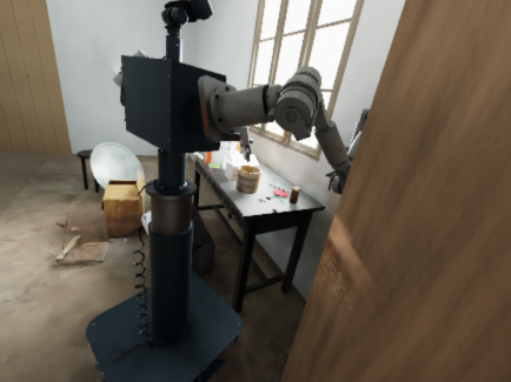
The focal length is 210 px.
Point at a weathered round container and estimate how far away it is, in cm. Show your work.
Position in the image: (245, 181)
Endpoints: (236, 177), (258, 181)
Size in pixels = √((258 - 236)² + (181 - 177)²) = 22 px
Physical size ≈ 13.1 cm
Depth = focal length × physical size / size in pixels = 210 × 13.1 / 22 = 125.0 cm
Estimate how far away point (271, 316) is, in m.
1.393
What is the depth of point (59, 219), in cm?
187.5
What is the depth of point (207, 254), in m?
1.549
